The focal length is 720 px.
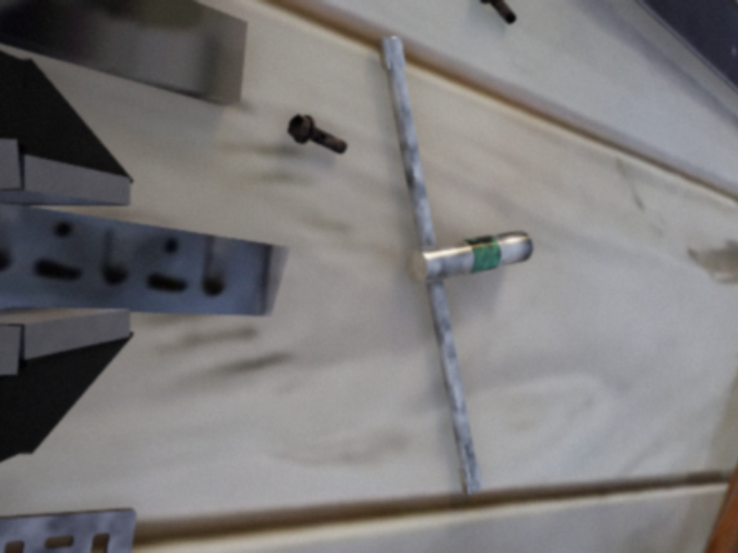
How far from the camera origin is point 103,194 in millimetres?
150

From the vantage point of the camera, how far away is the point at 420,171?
0.293 metres

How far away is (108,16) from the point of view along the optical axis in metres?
0.216

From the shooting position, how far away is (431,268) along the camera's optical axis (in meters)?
0.289

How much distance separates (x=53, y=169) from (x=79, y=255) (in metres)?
0.042

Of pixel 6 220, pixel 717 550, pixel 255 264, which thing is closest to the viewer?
pixel 6 220

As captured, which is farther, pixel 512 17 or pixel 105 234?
pixel 512 17

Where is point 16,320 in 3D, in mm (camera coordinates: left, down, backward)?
(63, 8, -133)

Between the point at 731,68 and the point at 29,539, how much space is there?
17.40 inches

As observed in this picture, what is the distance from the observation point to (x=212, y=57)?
235 millimetres

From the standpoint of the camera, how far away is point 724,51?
1.409 ft

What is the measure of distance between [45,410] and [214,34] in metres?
0.145

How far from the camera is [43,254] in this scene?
0.547 feet

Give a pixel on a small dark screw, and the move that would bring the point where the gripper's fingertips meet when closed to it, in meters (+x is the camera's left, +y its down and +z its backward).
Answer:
[308, 131], offset (-0.044, -0.048, -0.097)

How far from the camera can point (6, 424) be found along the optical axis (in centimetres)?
12.3

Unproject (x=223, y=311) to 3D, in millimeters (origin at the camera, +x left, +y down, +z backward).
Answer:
(38, 9, -192)

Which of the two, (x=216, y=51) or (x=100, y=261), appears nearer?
(x=100, y=261)
